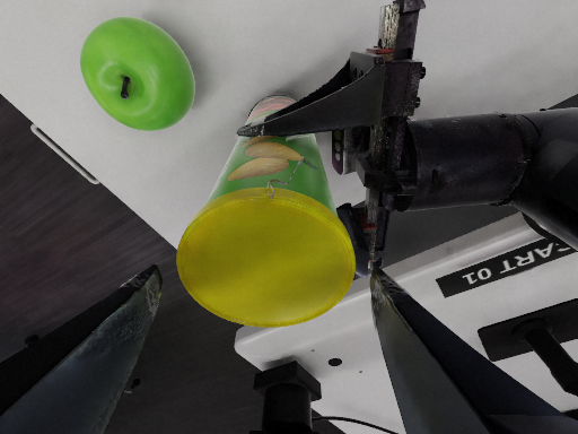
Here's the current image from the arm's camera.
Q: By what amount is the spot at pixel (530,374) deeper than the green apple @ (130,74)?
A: approx. 194 mm
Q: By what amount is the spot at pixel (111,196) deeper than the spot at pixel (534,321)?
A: approx. 775 mm
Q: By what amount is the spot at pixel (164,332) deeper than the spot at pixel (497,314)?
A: approx. 1285 mm
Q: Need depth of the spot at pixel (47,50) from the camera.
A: approx. 241 mm
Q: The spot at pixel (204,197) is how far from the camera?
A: approx. 325 mm
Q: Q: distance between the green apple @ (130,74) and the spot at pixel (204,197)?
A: approx. 155 mm
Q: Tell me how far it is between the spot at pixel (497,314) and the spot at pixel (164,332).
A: approx. 1720 mm
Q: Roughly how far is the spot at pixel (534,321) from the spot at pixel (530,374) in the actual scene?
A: approx. 149 mm
